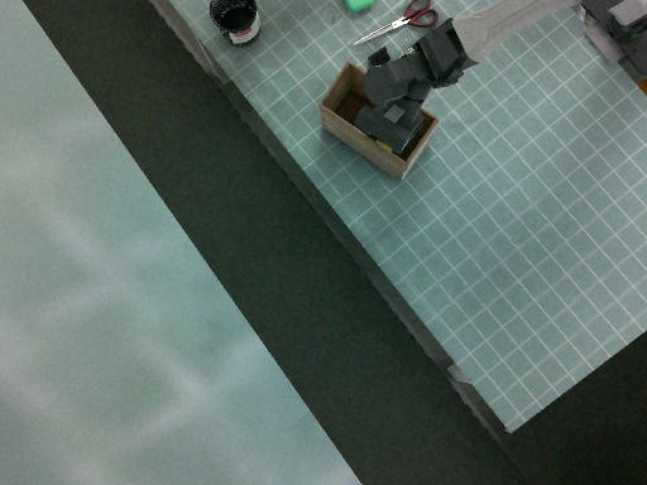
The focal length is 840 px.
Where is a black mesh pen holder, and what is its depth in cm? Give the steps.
Position in the image: (240, 18)
Opposite edges: (213, 23), (260, 23)
Apparent span = 260 − 213 = 47 px
True span ≈ 9.3 cm
Depth = focal length × true span ÷ apparent span = 840 × 9.3 ÷ 47 = 166.2 cm
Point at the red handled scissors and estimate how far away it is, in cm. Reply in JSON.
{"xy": [407, 13], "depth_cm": 162.4}
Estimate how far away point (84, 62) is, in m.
2.46
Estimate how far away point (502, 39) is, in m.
1.27
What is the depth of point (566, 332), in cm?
152.8
